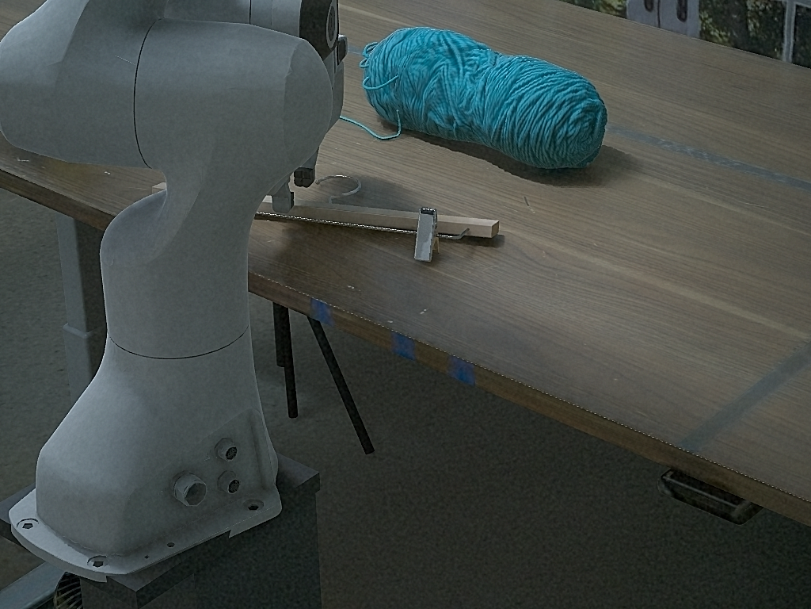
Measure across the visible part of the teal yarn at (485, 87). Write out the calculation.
Real size ≈ 9.9 cm
Opposite edges: (469, 141), (496, 51)
Size in pixels = √((496 − 469)² + (141 − 51)²) = 94 px
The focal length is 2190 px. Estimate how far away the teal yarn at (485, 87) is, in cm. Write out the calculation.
Depth = focal length × real size / size in pixels = 2190 × 9.9 / 94 = 230.6 cm
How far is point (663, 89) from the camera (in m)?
2.438
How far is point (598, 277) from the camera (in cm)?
205.6
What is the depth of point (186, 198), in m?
1.578
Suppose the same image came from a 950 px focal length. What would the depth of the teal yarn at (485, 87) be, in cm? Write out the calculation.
Depth = focal length × real size / size in pixels = 950 × 9.9 / 94 = 100.1 cm
